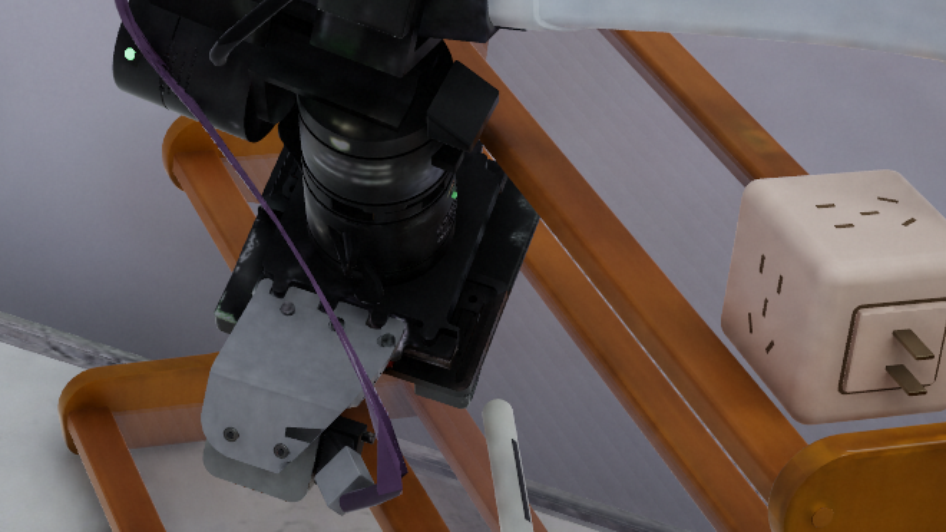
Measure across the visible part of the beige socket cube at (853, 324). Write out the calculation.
Actual span ≈ 7.9 cm
Edge pixels: (842, 172), (861, 419)
Span in pixels = √((861 − 842)² + (419 − 172)²) = 248 px
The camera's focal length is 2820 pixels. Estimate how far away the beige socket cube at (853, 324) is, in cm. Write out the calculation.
Distance from the camera = focal length × actual span ÷ span in pixels = 2820 × 7.9 ÷ 248 = 89.8 cm
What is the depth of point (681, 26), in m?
0.928
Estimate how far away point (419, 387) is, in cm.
106.8
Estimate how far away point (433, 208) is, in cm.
103.2
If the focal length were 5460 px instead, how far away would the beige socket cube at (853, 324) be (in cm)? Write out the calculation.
Distance from the camera = focal length × actual span ÷ span in pixels = 5460 × 7.9 ÷ 248 = 173.9 cm
